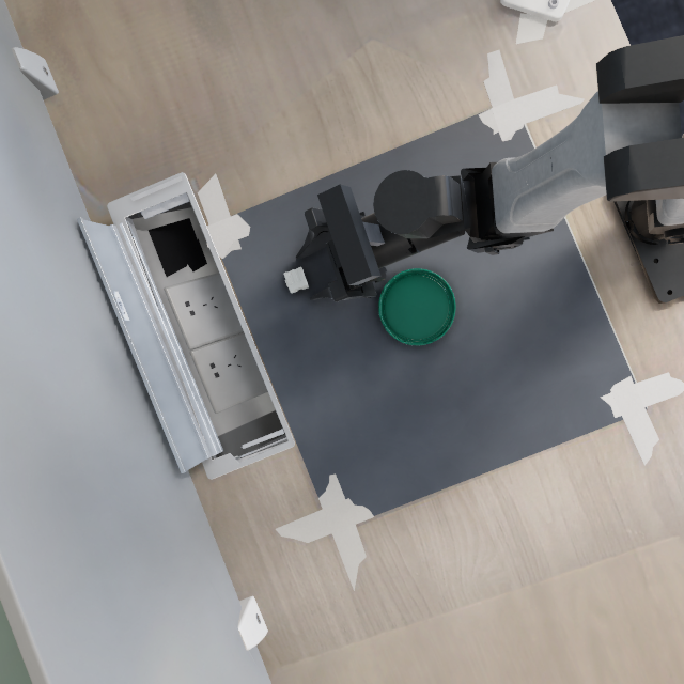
Find which of the spot at (540, 156) and the round green tray at (429, 302) lies farther from the camera.
[A] the round green tray at (429, 302)
[B] the spot at (540, 156)
Answer: [A] the round green tray at (429, 302)
Compared with the spot at (347, 104), is the spot at (638, 110) closer to the camera?
[A] No
[B] Yes
Answer: [B] Yes
Please tell me the depth of the outlet box lid at (171, 398) as seen from the camera.
[A] 17 in
[B] 30 in
Answer: [B] 30 in
Say the depth of the spot at (230, 4).
[A] 67 in
[B] 31 in
[C] 143 in
Answer: [B] 31 in
is the spot at (552, 103) closer than 70 in to the camera
[A] Yes
[B] No
Answer: [A] Yes
